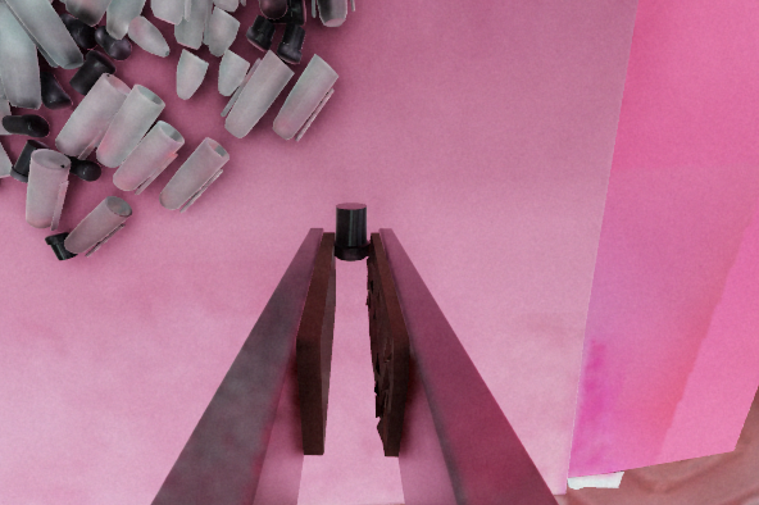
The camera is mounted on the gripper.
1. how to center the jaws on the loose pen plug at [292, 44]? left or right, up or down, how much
You'd go 20mm left and 62mm up.
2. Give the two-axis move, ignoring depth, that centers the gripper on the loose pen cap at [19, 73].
112mm left and 52mm up, roughly.
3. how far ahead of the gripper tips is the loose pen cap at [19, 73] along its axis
41mm along the approach axis.
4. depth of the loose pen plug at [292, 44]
About 103mm from the camera.
